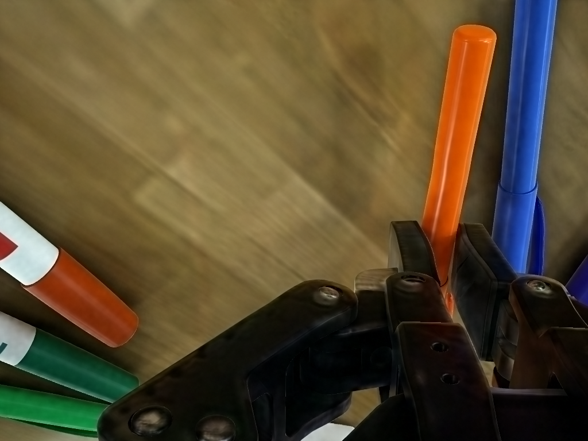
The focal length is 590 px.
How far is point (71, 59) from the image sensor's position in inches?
5.76

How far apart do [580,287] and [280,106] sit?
126mm

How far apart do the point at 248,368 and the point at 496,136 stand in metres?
0.113

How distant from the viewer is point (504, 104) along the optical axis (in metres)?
0.167

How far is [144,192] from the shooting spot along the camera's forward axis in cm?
17.4

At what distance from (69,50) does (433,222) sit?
0.337 ft

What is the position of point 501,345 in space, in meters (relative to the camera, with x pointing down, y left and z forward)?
(0.028, -0.047, 0.133)

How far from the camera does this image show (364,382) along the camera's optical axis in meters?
0.126

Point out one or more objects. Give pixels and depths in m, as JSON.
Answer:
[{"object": "blue marker", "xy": [522, 72], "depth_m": 0.151}, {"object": "orange marker", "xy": [476, 45], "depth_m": 0.126}]

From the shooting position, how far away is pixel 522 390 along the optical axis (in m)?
0.099

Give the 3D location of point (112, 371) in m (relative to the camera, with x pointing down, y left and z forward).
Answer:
(0.055, 0.066, 0.213)

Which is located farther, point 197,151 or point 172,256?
point 172,256

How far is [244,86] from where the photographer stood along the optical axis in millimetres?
156

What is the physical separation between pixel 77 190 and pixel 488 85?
121 millimetres

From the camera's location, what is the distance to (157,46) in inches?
5.76

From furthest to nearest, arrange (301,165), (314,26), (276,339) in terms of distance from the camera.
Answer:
(301,165) > (314,26) > (276,339)

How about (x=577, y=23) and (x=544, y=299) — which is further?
(x=577, y=23)

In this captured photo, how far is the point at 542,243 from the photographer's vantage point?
0.193 metres
